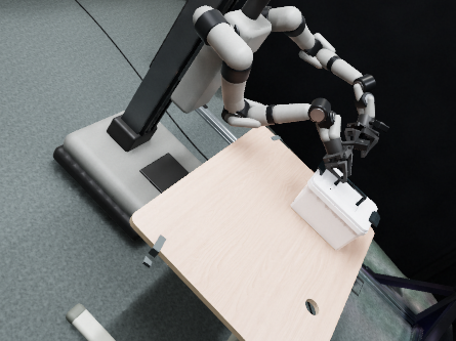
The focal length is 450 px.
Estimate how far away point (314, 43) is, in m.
1.754
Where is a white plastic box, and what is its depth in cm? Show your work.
Location: (321, 219)
Opposite edges: (298, 195), (347, 243)
Size in the image = √((347 − 298)² + (243 − 195)²) = 69 px
True size ≈ 21.8 cm
Distance = focal length × true size ÷ size in the image = 450 × 21.8 ÷ 69 = 142.2 cm
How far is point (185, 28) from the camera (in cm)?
153.3
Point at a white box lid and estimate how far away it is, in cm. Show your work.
Location: (355, 212)
Opposite edges: (315, 171), (370, 223)
Size in the image = √((370 − 315)² + (223 − 171)²) = 76 px
True size ≈ 23.9 cm
Distance = focal length × true size ÷ size in the image = 450 × 23.9 ÷ 76 = 141.5 cm
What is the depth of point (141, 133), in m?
1.798
